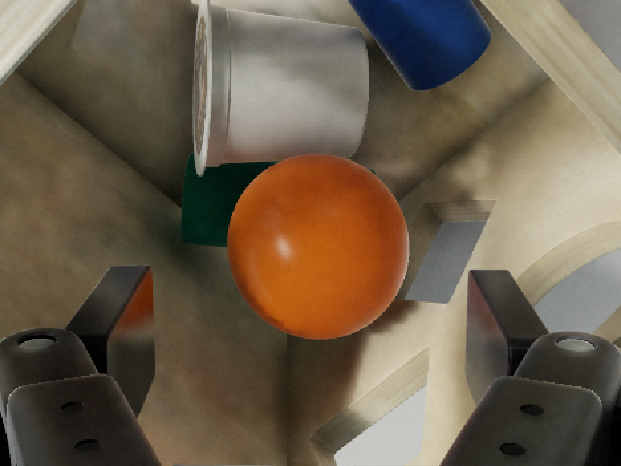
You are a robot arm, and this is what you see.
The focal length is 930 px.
1. the orange toy at (x=307, y=223) vs the surface at (x=377, y=102), which is further away
the surface at (x=377, y=102)
2. From where this photo was taken, how far away is the surface at (x=263, y=1)?
approx. 275 mm
3. Distance of the surface at (x=457, y=63) from the lens?
approx. 255 mm
4. From the camera's viewpoint, is the surface at (x=251, y=101) closer in than the surface at (x=191, y=122)? (Y/N)
Y
5. What's the distance to the surface at (x=303, y=410) from the camera position?
approx. 266 mm
